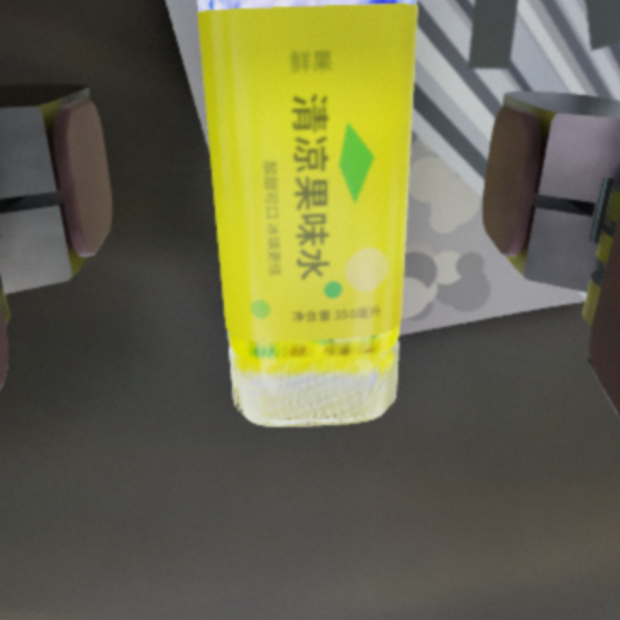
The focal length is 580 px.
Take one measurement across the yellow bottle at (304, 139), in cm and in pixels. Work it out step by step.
Actual size ~ 5.3 cm
Edge pixels: (210, 147), (411, 131)
Apparent size = sqrt((411 - 210)**2 + (147 - 131)**2) = 202 px
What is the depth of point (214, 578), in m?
0.295
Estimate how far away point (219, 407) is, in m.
0.251
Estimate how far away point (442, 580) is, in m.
0.303
